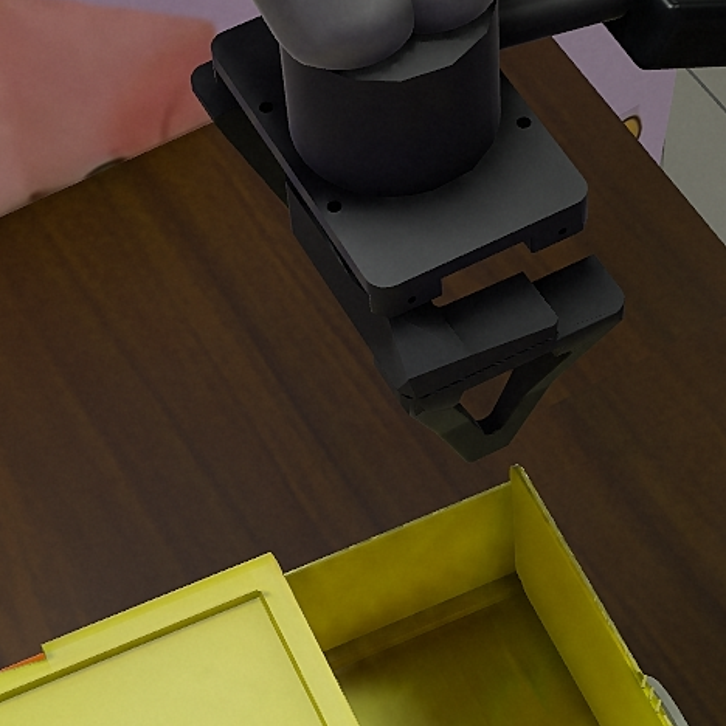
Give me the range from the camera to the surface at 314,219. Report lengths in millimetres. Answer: Estimated at 720 millimetres.
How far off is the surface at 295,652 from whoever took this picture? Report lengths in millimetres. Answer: Somewhere near 809 millimetres.
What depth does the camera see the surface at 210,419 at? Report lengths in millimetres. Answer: The surface at 210,419 sits about 1129 millimetres away.
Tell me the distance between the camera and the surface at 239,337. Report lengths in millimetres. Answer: 1153 millimetres from the camera.
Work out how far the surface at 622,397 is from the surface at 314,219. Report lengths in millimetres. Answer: Best guess: 424 millimetres.
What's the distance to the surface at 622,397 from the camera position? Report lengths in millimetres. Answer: Around 1124 millimetres.
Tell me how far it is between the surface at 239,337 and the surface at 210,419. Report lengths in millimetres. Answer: They're about 43 millimetres apart.
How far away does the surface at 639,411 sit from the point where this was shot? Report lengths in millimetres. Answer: Its depth is about 1119 millimetres.
